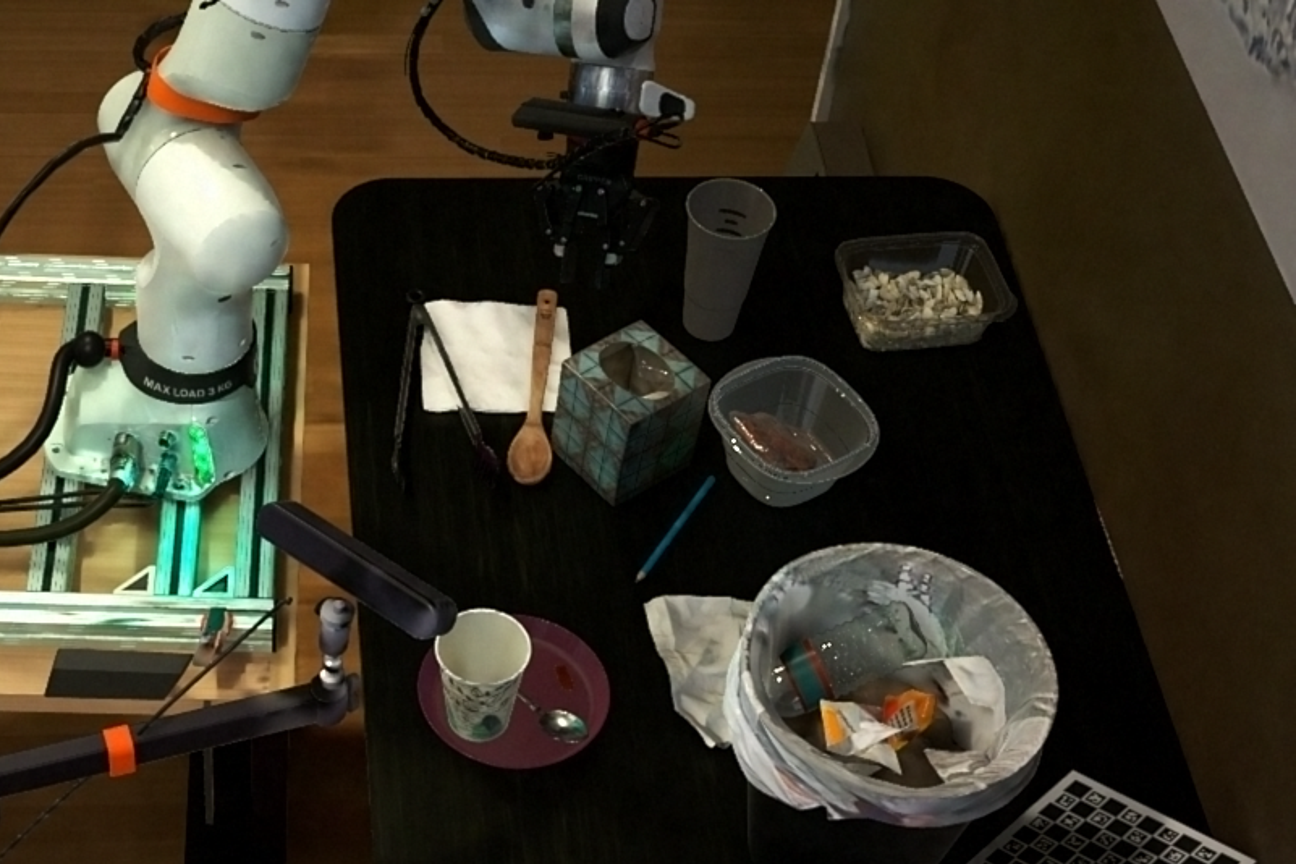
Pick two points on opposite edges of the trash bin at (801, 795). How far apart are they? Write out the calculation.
True size ~ 31.7 cm
Edges: (747, 832), (995, 584)
Size in pixels = sqrt((995 - 747)**2 + (832 - 584)**2) = 351 px
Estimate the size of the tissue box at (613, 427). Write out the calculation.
True size ~ 17.0 cm
Edges: (574, 469), (682, 354)
Size in pixels = sqrt((682 - 574)**2 + (469 - 354)**2) = 158 px
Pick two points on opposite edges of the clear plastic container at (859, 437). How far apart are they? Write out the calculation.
True size ~ 15.9 cm
Edges: (746, 364), (831, 485)
Size in pixels = sqrt((831 - 746)**2 + (485 - 364)**2) = 148 px
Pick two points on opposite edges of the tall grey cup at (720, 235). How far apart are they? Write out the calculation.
True size ~ 18.0 cm
Edges: (686, 328), (741, 181)
Size in pixels = sqrt((741 - 686)**2 + (328 - 181)**2) = 157 px
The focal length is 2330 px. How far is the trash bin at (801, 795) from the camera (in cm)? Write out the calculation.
Depth = focal length * true size / size in pixels = 2330 * 31.7 / 351 = 210.4 cm
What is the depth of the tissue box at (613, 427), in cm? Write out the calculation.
Depth = focal length * true size / size in pixels = 2330 * 17.0 / 158 = 250.7 cm
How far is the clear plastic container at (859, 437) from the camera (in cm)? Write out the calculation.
Depth = focal length * true size / size in pixels = 2330 * 15.9 / 148 = 250.3 cm
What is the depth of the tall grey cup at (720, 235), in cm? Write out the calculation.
Depth = focal length * true size / size in pixels = 2330 * 18.0 / 157 = 267.1 cm
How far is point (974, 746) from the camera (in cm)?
208.3
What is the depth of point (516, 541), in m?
2.422
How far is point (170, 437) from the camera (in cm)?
227.0
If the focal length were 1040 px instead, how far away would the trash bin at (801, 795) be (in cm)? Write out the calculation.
Depth = focal length * true size / size in pixels = 1040 * 31.7 / 351 = 93.9 cm
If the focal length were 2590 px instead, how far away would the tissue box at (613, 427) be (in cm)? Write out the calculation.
Depth = focal length * true size / size in pixels = 2590 * 17.0 / 158 = 278.7 cm
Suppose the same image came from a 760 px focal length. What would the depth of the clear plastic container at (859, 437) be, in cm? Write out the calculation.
Depth = focal length * true size / size in pixels = 760 * 15.9 / 148 = 81.6 cm
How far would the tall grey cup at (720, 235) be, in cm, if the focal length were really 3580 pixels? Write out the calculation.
Depth = focal length * true size / size in pixels = 3580 * 18.0 / 157 = 410.4 cm
